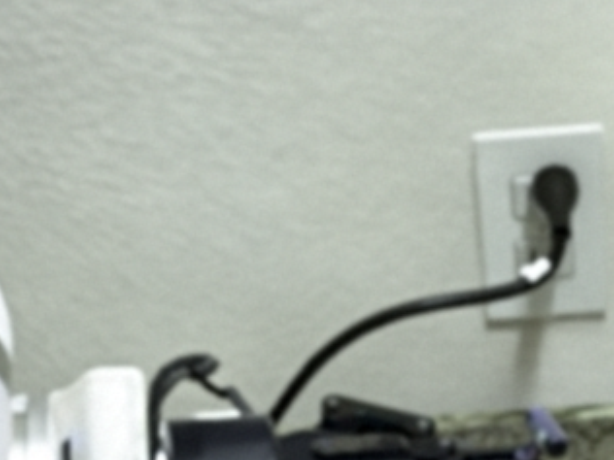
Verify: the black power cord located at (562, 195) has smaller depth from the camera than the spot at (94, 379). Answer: no
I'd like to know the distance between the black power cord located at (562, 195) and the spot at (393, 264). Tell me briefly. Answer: Roughly 0.120 m in a straight line.
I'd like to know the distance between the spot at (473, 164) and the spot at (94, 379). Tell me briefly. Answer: Straight line: 0.319 m.
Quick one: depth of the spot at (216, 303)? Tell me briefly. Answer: I'd say 0.844 m.
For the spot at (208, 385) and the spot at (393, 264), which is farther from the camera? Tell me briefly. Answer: I'd go with the spot at (393, 264).
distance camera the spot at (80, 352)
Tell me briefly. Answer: Around 0.867 m.
